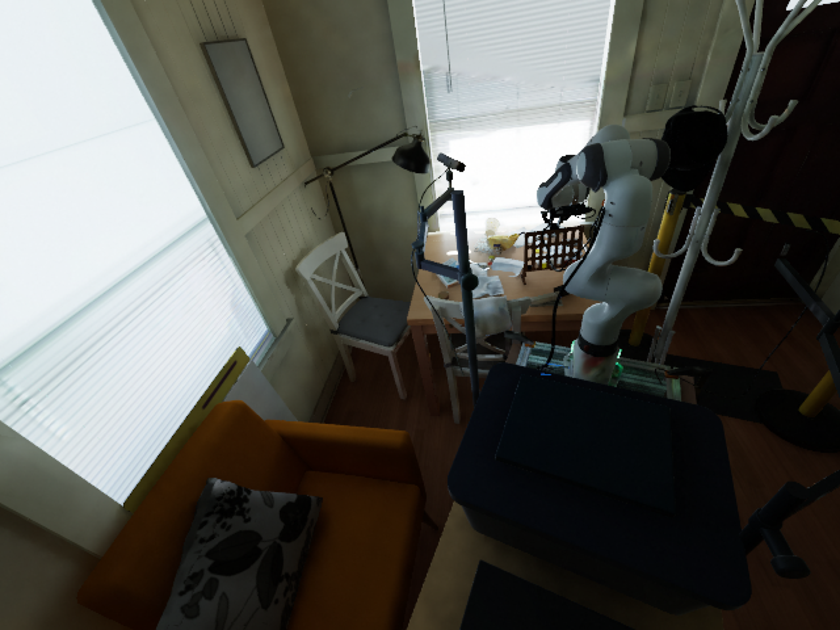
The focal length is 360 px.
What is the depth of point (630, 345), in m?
2.24
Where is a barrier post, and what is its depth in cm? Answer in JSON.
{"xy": [818, 419], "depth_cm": 171.0}
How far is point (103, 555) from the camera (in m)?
0.96
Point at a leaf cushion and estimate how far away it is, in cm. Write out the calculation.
Pixel: (261, 561)
Opposite edges: (182, 547), (300, 580)
Apparent size = sqrt((300 - 182)^2 + (580 - 547)^2) = 123 px
True size: about 37.6 cm
Depth = focal length * true size / apparent size = 360 * 37.6 / 123 = 110.0 cm
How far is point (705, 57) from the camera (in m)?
1.68
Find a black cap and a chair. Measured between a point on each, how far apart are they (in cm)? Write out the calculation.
Black cap: pixel (701, 143), depth: about 112.7 cm
Chair: pixel (364, 327), depth: about 210.7 cm
Offset in the image plane: about 133.9 cm
Depth offset = 210.7 - 112.7 = 98.0 cm
Total distance = sqrt(offset in the image plane^2 + depth offset^2) = sqrt(133.9^2 + 98.0^2) = 165.9 cm
